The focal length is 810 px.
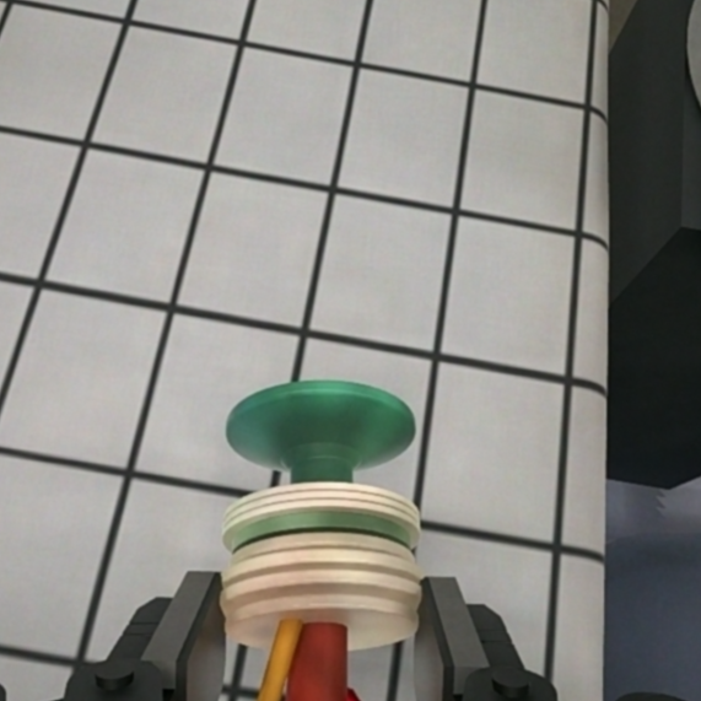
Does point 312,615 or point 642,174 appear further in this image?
point 642,174

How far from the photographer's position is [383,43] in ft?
0.880

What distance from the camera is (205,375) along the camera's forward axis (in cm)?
22.6

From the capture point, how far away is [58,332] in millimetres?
228

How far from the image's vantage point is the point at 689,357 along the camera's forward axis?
347 mm

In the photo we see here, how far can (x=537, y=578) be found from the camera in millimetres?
212

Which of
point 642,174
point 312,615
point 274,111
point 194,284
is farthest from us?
point 642,174

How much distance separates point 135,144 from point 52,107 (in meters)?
0.029

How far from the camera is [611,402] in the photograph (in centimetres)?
41.6

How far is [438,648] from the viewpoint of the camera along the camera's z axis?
0.120 m

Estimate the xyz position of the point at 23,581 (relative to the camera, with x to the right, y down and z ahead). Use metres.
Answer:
(-0.082, 0.058, 0.205)

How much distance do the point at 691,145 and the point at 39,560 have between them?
233mm

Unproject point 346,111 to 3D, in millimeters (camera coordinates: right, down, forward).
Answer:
(-1, -76, 258)

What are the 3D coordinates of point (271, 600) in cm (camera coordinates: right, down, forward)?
(-1.3, 4.2, 13.6)

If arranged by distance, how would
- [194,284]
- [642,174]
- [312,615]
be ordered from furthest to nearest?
[642,174] > [194,284] > [312,615]

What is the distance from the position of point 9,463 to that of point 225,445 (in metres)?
0.056

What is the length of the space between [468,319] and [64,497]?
0.397 ft

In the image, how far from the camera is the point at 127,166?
247 millimetres

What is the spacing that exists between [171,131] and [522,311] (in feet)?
0.397

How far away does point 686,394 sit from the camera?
1.275ft

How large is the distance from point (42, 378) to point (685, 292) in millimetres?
220

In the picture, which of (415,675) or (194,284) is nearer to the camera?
(415,675)

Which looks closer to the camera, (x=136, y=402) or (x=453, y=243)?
(x=136, y=402)
